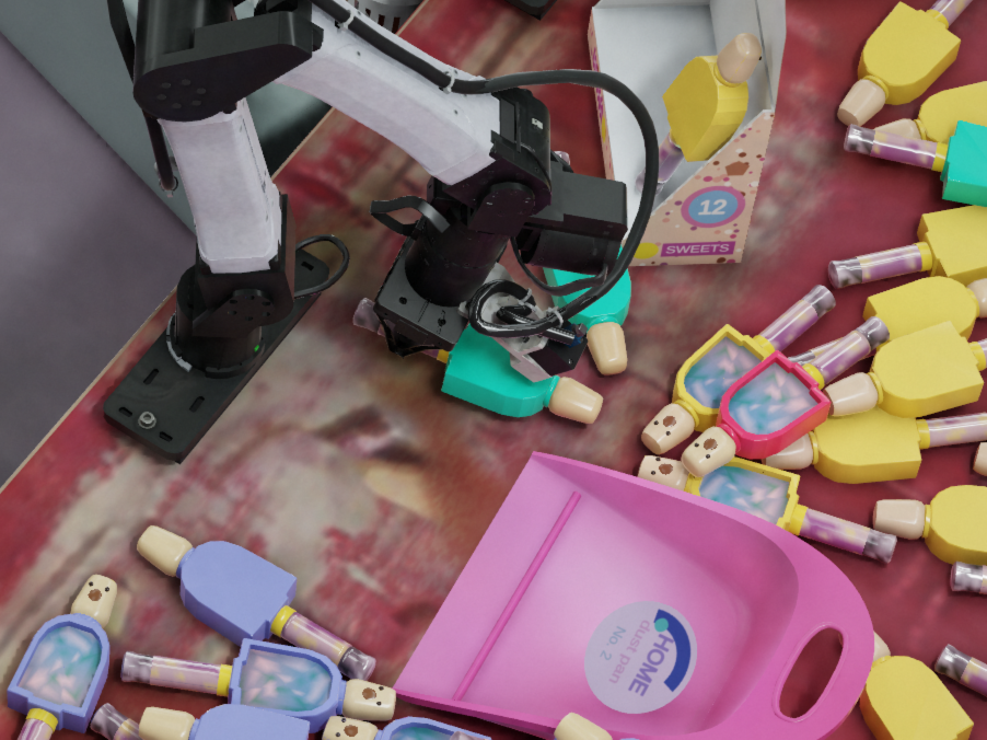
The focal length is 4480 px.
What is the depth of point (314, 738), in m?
3.096
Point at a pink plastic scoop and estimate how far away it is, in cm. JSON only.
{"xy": [527, 626], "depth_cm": 315.3}
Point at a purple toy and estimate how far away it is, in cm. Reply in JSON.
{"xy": [278, 667], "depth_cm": 310.1}
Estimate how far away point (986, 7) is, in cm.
348.4
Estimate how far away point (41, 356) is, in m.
3.994
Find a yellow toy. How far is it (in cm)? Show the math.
Position in the image: (926, 365)
Endpoints: (897, 338), (919, 416)
Size in the image = sqrt((919 - 897)^2 + (416 - 338)^2) = 81 px
True size ≈ 5.9 cm
Depth = focal length * true size / size in the image = 4480 * 5.9 / 81 = 326.3 cm
